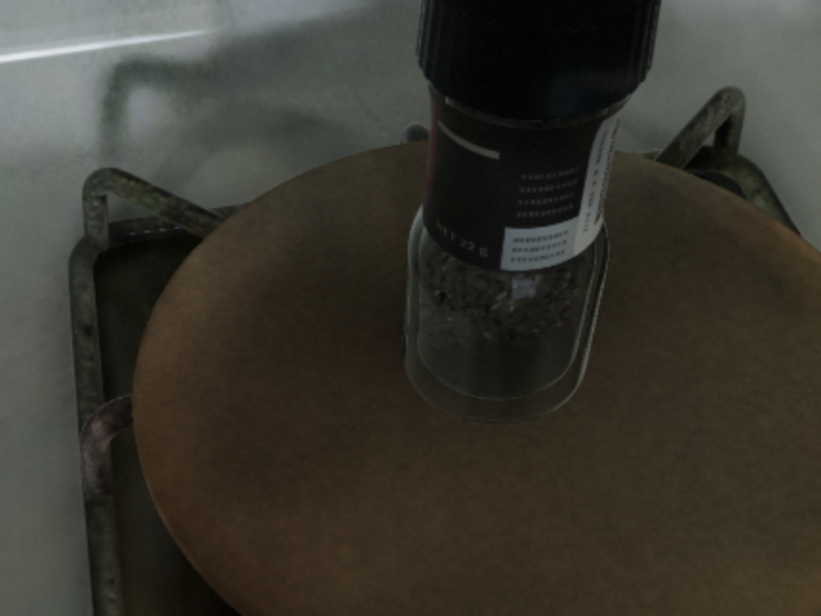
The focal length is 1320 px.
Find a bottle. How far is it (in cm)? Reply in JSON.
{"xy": [484, 357], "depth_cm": 28.6}
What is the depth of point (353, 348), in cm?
32.4
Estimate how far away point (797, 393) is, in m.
0.305
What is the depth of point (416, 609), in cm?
27.6
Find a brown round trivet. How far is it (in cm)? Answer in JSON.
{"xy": [728, 546], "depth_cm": 28.1}
